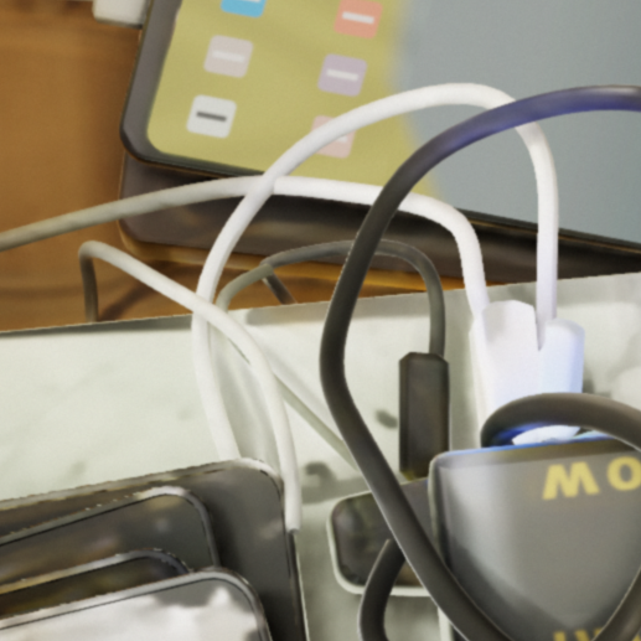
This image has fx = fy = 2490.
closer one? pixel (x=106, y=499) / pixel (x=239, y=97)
pixel (x=106, y=499)
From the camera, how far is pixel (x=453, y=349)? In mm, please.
484
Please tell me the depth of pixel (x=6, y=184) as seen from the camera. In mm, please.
673
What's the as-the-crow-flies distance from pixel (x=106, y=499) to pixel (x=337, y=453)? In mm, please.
59
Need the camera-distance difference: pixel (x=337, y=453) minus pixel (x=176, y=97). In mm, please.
-162
